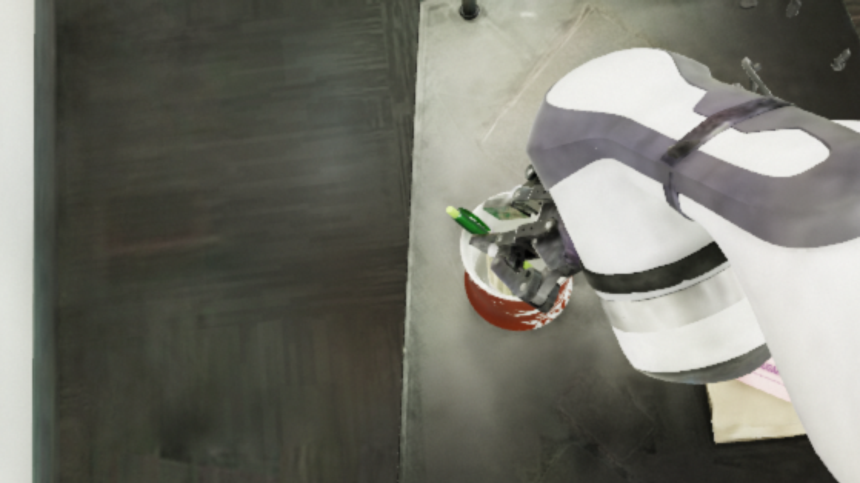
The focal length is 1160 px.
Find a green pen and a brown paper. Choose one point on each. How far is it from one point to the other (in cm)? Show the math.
Green pen: pixel (462, 217), depth ≈ 89.6 cm
Brown paper: pixel (759, 406), depth ≈ 94.6 cm
Gap in the image plane ≈ 28.8 cm
Depth gap = 94.6 - 89.6 = 5.0 cm
Distance = √(gap in the image plane² + depth gap²) = √(28.8² + 5.0²) = 29.2 cm
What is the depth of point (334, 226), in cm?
208.1
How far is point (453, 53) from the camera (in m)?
1.07
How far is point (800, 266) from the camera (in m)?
0.41
